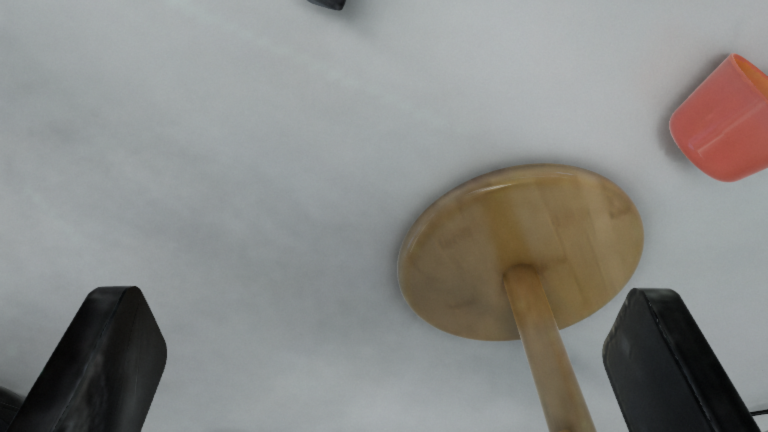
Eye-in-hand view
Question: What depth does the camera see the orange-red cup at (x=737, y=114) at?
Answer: 22.0 cm.

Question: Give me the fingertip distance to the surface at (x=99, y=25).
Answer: 20.6 cm.

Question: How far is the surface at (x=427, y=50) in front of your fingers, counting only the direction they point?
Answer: 16.5 cm.

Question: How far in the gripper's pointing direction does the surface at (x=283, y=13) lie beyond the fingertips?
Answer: 16.2 cm.

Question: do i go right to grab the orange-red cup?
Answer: Yep.

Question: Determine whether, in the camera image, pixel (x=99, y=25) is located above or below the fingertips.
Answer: Above.

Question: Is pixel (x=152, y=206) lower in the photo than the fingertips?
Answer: Nope.

